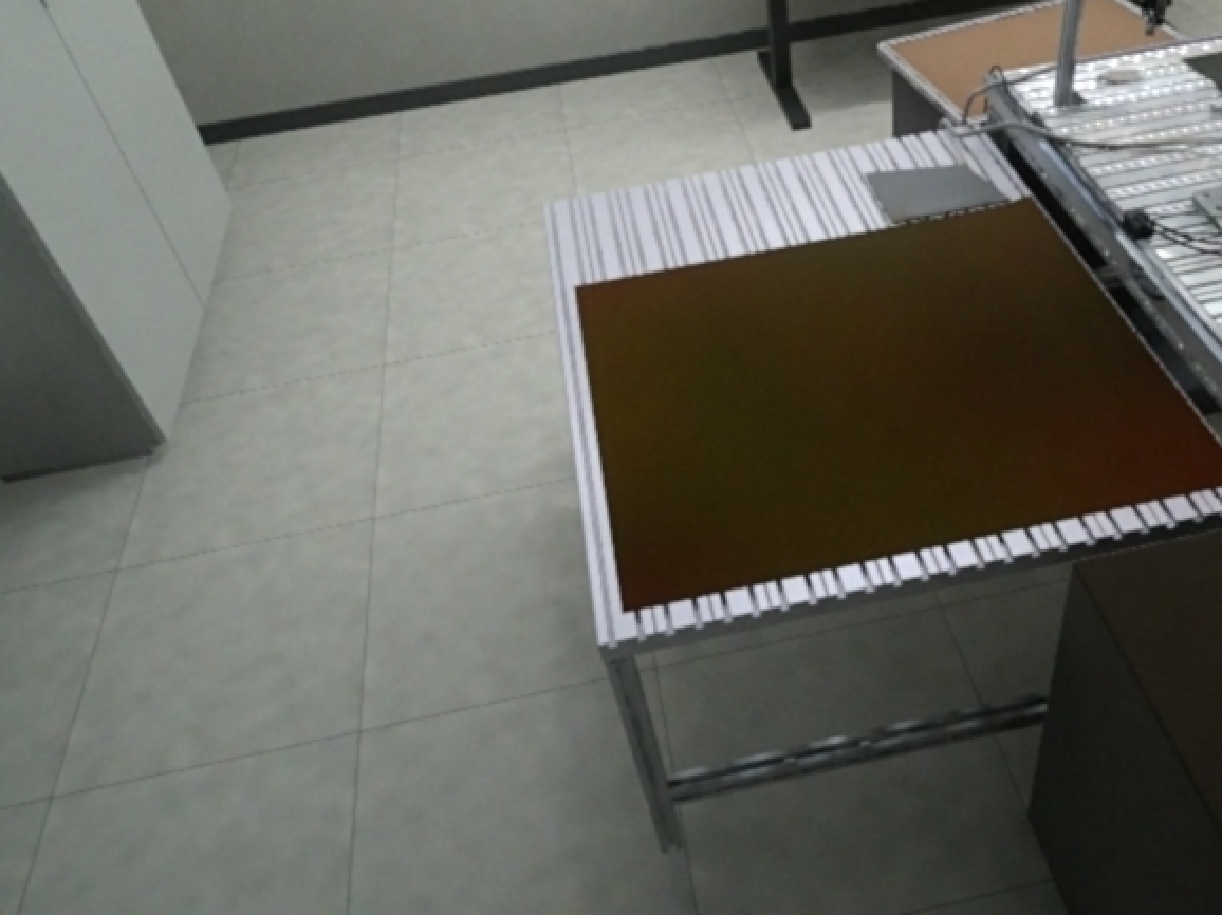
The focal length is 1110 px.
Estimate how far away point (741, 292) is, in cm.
203.8
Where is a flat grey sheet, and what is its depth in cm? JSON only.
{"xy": [927, 195], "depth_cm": 220.4}
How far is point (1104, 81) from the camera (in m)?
2.280
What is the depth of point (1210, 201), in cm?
190.3
